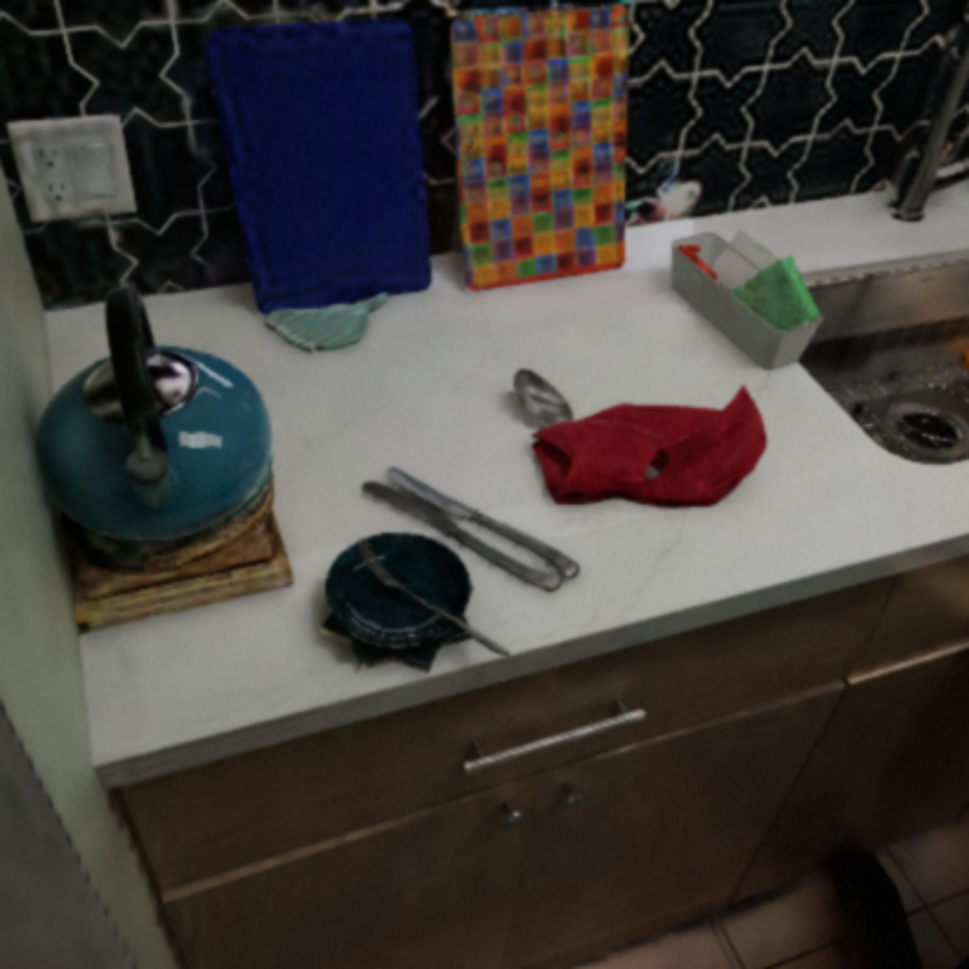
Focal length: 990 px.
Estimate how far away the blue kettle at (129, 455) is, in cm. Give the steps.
Actual span ≈ 18.9 cm
Endpoints: (77, 522), (210, 354)
Span in the image = √((210 − 77)² + (522 − 354)²) = 214 px
Depth = focal length × actual span / span in the image = 990 × 18.9 / 214 = 87.4 cm
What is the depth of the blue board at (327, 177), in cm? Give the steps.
Actual span ≈ 31.9 cm
Endpoints: (306, 24), (346, 304)
Span in the image = √((346 − 306)² + (304 − 24)²) = 283 px
Depth = focal length × actual span / span in the image = 990 × 31.9 / 283 = 111.6 cm
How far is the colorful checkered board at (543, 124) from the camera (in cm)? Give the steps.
Actual span ≈ 31.9 cm
Endpoints: (538, 12), (552, 280)
Span in the image = √((552 − 538)² + (280 − 12)²) = 268 px
Depth = focal length × actual span / span in the image = 990 × 31.9 / 268 = 117.8 cm
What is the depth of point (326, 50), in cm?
110.0
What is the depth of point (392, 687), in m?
0.846
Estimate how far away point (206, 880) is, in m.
0.974
